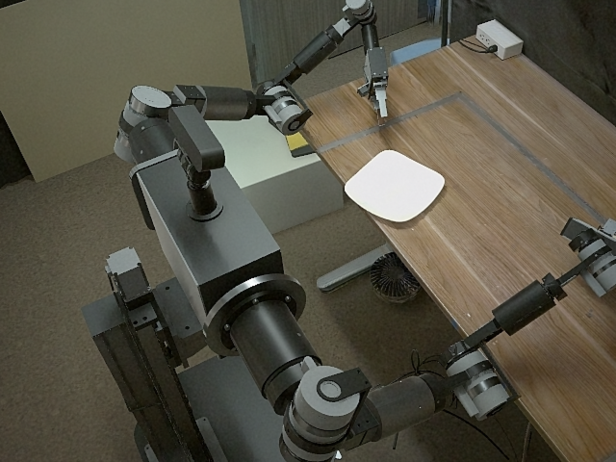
(1) Next, the distance between the white power outlet box seen at (x=493, y=34) and the white plate seen at (x=417, y=185). Measure in metres. Roughly is fine. Number only.
Solution: 0.7
(2) Check whether the white power outlet box seen at (x=493, y=34) lies at a greater depth than the white plate seen at (x=417, y=185). (Y/N)
Solution: Y
(3) The spot at (x=500, y=238) closer than 0.8 m to the lens? (Y/N)
Solution: N
(4) I'm wondering how far the spot at (x=33, y=392) is from the spot at (x=550, y=37). Measure in metres. Roughly is fine. Number only.
Solution: 2.0
(5) Please estimate how far the spot at (x=500, y=238) lies from the spot at (x=431, y=211). Measure in metres. Roughly is fine. Number only.
Solution: 0.2
(6) In this picture, how far from the camera is the spot at (x=58, y=454), in metres? Roughly is fine. Number only.
Solution: 2.4
